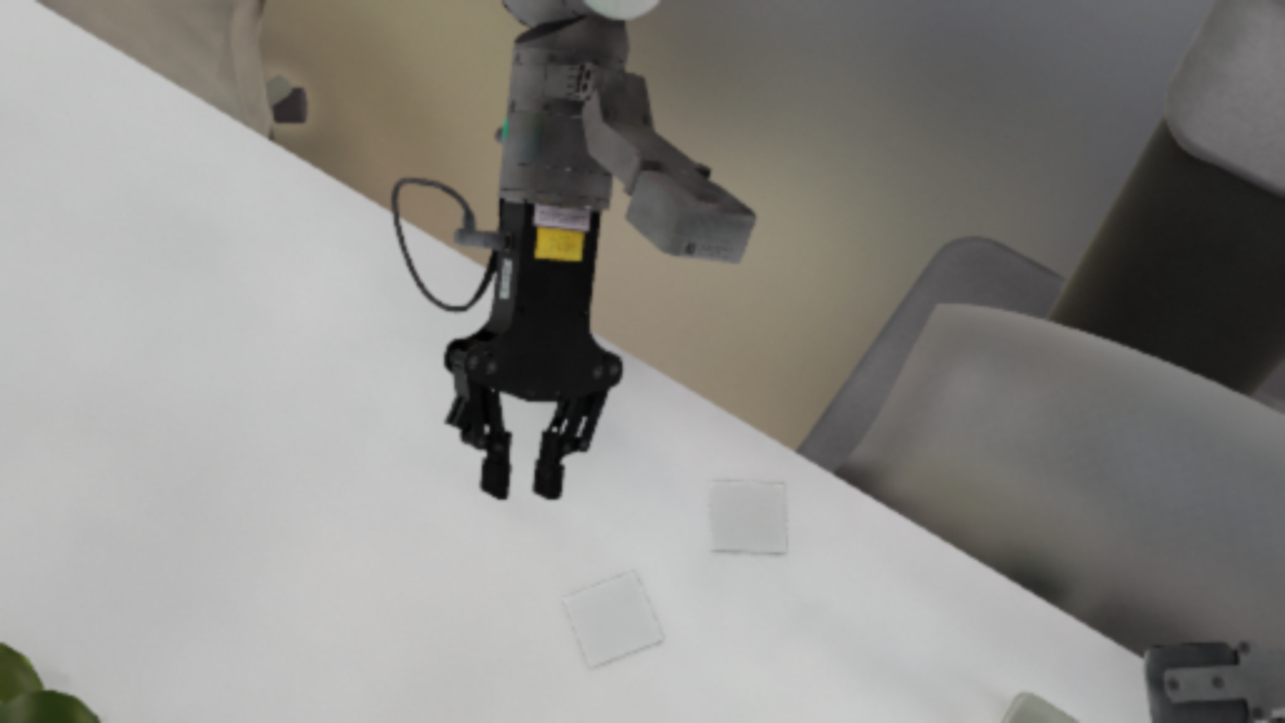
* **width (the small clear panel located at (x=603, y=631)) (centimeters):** 5
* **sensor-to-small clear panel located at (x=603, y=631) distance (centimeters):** 81
